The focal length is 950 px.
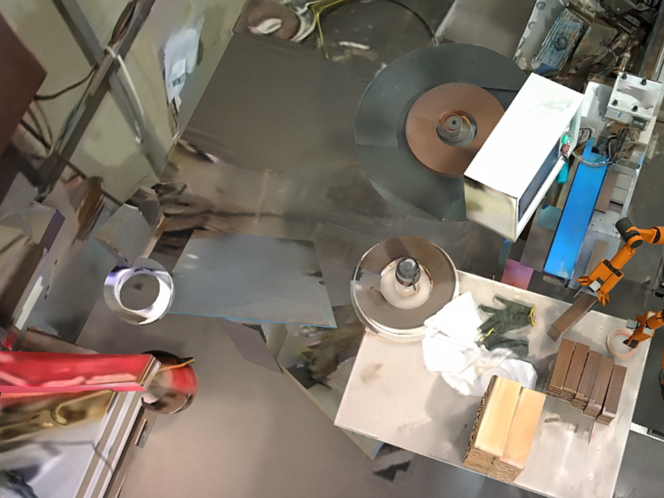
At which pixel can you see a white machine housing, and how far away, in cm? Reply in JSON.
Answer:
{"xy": [531, 161], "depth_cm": 307.2}

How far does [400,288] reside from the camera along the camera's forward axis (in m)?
3.51

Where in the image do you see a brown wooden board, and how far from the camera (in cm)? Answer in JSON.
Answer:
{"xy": [574, 314], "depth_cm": 336.8}

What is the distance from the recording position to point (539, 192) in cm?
335.9

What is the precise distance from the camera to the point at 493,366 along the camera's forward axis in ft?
11.35

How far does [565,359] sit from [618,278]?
0.34 m

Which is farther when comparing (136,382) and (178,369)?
(178,369)

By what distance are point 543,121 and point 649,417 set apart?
1430 millimetres

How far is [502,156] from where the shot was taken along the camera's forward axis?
3096 millimetres

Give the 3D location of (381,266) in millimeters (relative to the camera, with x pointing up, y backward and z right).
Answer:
(-67, -3610, 190)

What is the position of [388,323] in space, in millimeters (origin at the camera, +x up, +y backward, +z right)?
(-277, -3530, 209)

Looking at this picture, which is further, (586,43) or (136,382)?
(586,43)

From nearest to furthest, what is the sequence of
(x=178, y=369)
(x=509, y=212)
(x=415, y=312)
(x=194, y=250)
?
(x=509, y=212), (x=415, y=312), (x=194, y=250), (x=178, y=369)

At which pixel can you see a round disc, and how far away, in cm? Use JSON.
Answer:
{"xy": [403, 318], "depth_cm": 353.2}

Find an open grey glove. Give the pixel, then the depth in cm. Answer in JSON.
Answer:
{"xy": [518, 316], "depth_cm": 351.2}

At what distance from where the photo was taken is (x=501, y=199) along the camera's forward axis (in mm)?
3087

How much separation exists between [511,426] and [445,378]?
47.2 cm

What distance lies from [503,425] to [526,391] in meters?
0.14

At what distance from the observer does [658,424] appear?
3.81m

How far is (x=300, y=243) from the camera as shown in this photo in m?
3.78

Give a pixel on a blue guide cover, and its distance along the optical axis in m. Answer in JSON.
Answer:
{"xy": [557, 258], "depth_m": 3.467}

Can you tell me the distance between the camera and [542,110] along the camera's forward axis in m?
3.14
